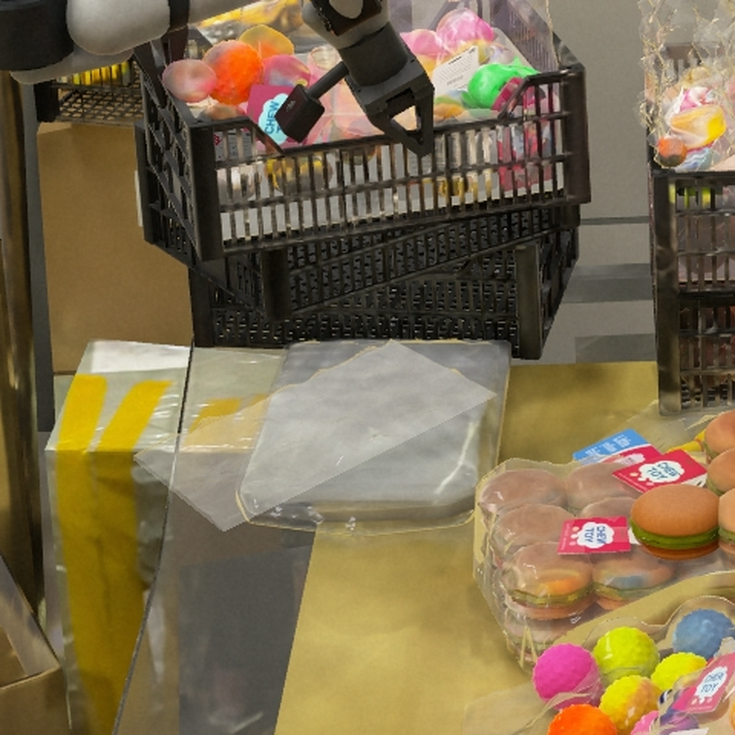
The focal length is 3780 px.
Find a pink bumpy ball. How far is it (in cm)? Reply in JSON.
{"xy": [567, 660], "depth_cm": 338.9}
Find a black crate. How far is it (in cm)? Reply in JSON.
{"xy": [189, 138], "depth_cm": 351.8}
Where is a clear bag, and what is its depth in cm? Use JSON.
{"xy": [219, 470], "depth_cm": 380.7}
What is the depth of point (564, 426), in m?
3.931
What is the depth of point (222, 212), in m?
3.552
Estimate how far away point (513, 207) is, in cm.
363.8
